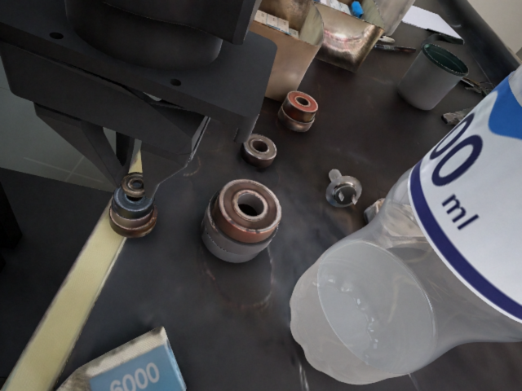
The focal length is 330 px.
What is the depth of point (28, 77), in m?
0.11
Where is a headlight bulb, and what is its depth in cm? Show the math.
Pixel: (344, 195)
Edges: (327, 186), (361, 192)
Apparent span = sqrt((361 - 327)^2 + (192 - 186)^2) = 35 px
True span: about 3.3 cm
Depth = focal length * true span / apparent span = 330 * 3.3 / 35 = 31.1 cm
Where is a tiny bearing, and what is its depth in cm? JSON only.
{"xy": [139, 178], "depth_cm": 20.2}
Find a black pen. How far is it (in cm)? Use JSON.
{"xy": [409, 50], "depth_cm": 63.9}
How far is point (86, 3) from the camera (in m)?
0.10
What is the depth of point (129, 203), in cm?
20.7
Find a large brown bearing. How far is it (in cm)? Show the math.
Pixel: (236, 224)
Edges: (217, 196), (276, 225)
Apparent span = sqrt((276 - 217)^2 + (225 - 196)^2) = 66 px
True span: about 4.4 cm
Depth = focal length * true span / apparent span = 330 * 4.4 / 66 = 22.0 cm
